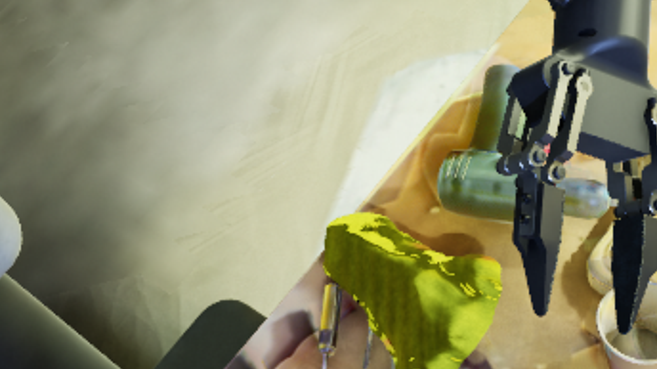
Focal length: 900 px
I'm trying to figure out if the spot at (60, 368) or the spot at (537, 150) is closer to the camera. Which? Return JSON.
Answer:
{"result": "spot at (537, 150)"}
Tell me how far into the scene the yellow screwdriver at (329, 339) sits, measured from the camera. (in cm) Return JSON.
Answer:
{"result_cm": 86.4}
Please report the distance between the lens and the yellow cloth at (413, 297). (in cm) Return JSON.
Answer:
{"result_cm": 82.4}
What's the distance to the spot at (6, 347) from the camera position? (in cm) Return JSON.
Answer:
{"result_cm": 79.4}
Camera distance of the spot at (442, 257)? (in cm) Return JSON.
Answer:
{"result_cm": 84.2}
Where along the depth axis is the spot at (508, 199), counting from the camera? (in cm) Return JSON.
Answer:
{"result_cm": 84.8}
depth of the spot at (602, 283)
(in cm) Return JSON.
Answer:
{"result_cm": 81.2}
